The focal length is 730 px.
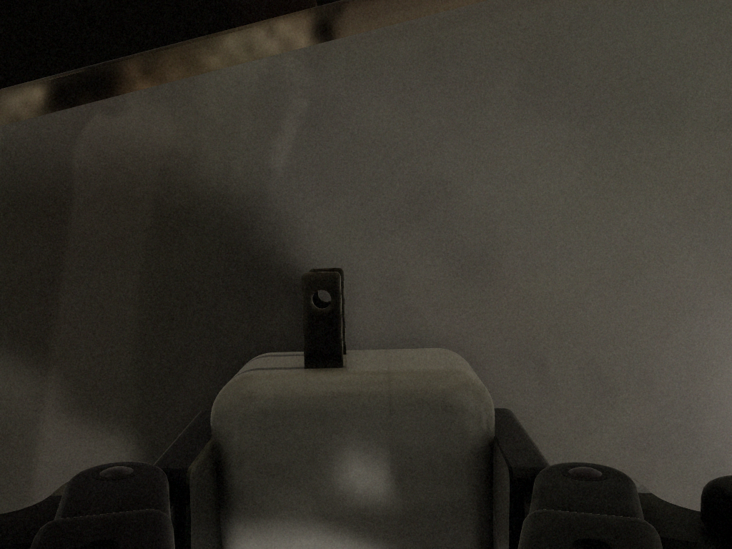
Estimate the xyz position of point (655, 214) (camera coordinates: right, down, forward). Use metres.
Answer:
(0.069, -0.014, 0.172)

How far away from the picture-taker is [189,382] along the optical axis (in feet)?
0.580

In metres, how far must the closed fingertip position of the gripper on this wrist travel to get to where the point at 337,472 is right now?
0.026

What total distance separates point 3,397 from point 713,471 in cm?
17.4

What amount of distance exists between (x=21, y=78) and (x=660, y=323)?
3.100 feet

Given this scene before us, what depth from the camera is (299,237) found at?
17.4 centimetres

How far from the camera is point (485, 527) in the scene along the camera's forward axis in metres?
0.112

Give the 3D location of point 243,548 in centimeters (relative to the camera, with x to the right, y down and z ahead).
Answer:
(-1.9, 4.2, 11.2)

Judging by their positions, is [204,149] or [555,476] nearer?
[555,476]

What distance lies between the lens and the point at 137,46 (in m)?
0.920

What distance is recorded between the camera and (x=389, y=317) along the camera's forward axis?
0.175 meters

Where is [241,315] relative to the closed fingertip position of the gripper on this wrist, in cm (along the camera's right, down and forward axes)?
(-2.8, -2.5, 3.9)

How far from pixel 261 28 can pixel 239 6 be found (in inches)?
4.51

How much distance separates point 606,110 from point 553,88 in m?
0.014

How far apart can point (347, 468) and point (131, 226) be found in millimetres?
93

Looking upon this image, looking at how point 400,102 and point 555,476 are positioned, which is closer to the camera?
point 555,476

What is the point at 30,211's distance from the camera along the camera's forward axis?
175mm

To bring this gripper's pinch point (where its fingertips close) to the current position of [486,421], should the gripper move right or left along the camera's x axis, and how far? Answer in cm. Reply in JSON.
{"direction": "right", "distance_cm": 2.0}

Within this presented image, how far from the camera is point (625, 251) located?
0.568ft

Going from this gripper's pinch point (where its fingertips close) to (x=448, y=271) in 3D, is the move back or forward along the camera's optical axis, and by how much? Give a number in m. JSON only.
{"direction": "forward", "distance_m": 0.038}

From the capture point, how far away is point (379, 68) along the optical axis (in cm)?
17.1

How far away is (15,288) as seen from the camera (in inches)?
6.94

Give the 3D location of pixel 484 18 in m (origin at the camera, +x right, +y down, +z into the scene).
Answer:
(0.028, -0.060, 0.170)

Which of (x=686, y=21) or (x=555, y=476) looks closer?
(x=555, y=476)

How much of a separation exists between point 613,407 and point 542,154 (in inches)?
2.49
